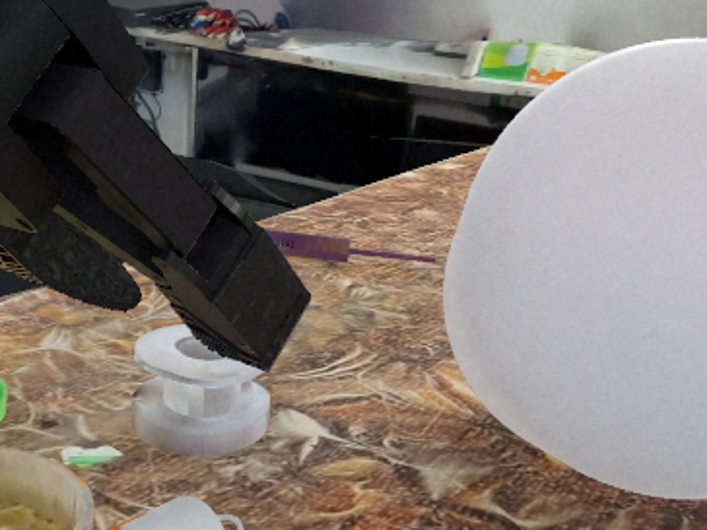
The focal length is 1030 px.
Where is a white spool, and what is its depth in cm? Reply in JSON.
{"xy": [210, 393], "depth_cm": 37.2}
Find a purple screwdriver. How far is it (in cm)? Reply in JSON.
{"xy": [294, 239], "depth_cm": 59.5}
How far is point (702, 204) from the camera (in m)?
0.258
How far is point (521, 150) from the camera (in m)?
0.272
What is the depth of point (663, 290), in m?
0.259
